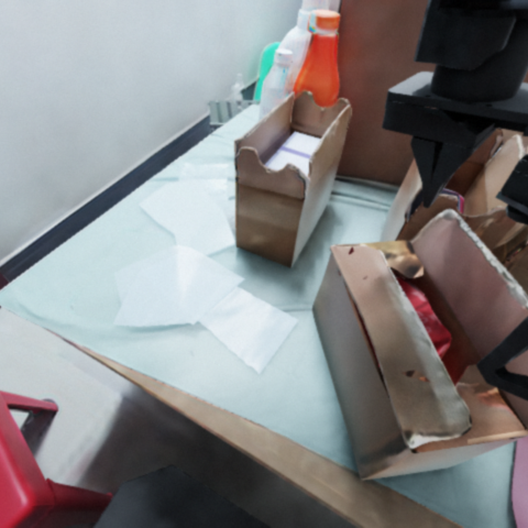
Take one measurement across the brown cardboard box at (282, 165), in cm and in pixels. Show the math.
Physical size ≈ 29.8 cm
Edge pixels: (258, 255), (303, 91)
Apparent size = √((303 − 258)² + (255 − 91)²) = 170 px
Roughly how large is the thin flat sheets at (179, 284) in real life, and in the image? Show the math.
Physical size ≈ 17.9 cm
Edge pixels: (117, 287), (241, 282)
Apparent size = √((241 − 117)² + (287 − 282)²) = 124 px
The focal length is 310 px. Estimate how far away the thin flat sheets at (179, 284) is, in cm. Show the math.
Depth = focal length × physical size ÷ apparent size = 310 × 17.9 ÷ 124 = 44.8 cm
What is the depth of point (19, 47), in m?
0.821
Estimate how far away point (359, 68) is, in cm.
54.8
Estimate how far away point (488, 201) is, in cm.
43.4
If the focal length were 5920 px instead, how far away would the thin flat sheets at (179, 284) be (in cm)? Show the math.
Depth = focal length × physical size ÷ apparent size = 5920 × 17.9 ÷ 124 = 854.6 cm
